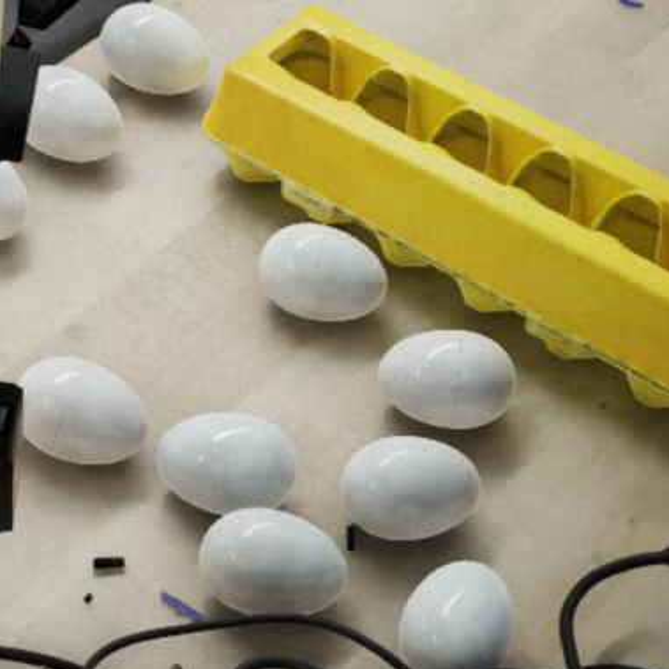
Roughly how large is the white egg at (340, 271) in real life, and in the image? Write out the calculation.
Real size: about 6.0 cm
Edges: (259, 271), (384, 271)
Apparent size = 384 - 259 = 125 px
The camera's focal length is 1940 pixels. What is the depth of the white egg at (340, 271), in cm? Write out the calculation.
Depth = focal length * real size / apparent size = 1940 * 6.0 / 125 = 93.1 cm
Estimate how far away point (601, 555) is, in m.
0.862
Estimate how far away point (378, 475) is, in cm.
83.2
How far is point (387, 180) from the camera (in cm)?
93.8
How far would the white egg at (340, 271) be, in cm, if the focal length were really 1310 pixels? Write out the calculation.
Depth = focal length * real size / apparent size = 1310 * 6.0 / 125 = 62.9 cm
